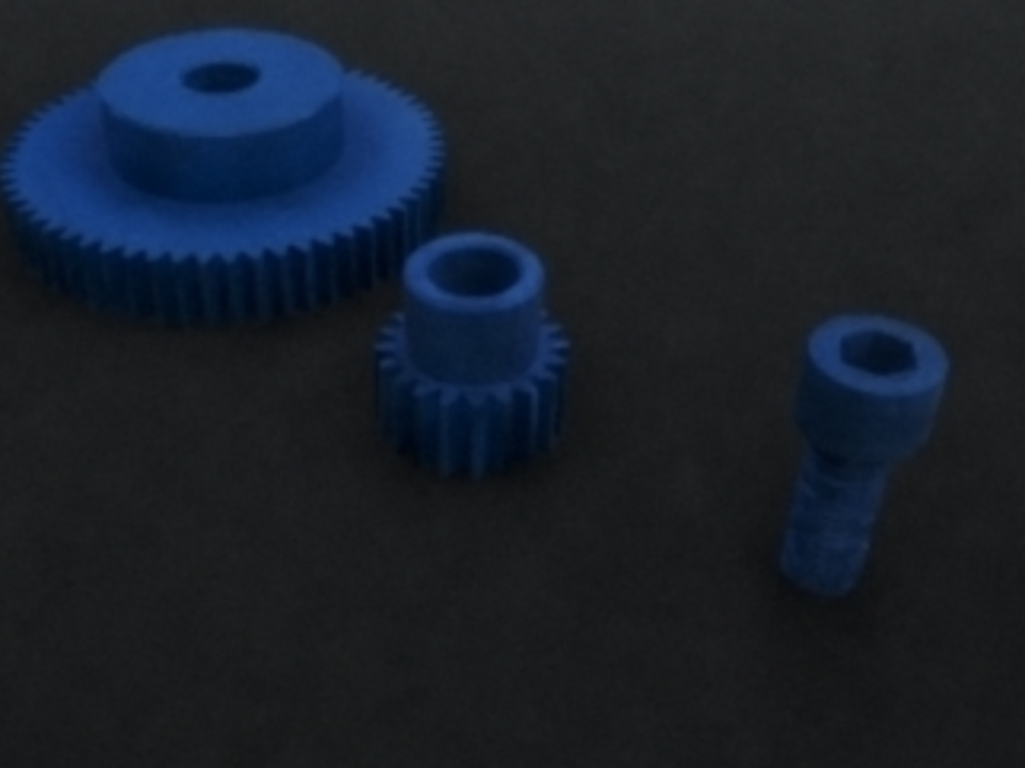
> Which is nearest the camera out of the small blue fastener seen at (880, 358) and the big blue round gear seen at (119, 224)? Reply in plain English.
Between the small blue fastener seen at (880, 358) and the big blue round gear seen at (119, 224), the one closer to the camera is the small blue fastener.
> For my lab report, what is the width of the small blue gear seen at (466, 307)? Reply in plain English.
The breadth of the small blue gear seen at (466, 307) is about 0.022 meters.
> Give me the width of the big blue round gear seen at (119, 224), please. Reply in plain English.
The true width of the big blue round gear seen at (119, 224) is 0.060 meters.
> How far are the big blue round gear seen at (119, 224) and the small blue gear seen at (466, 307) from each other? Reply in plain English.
A string stretched from the big blue round gear seen at (119, 224) to the small blue gear seen at (466, 307) would measure 0.057 meters.
